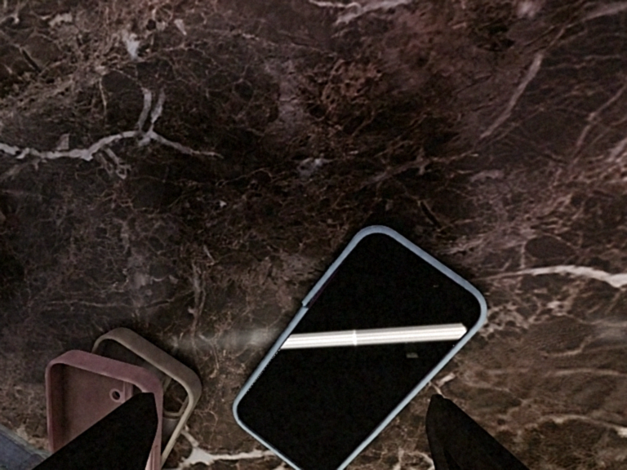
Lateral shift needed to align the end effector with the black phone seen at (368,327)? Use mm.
right 36
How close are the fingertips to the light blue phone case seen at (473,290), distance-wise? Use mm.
98
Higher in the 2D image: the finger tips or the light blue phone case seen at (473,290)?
the light blue phone case seen at (473,290)
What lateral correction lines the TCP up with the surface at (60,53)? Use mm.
left 140
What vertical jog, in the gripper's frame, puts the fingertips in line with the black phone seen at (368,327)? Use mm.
down 11
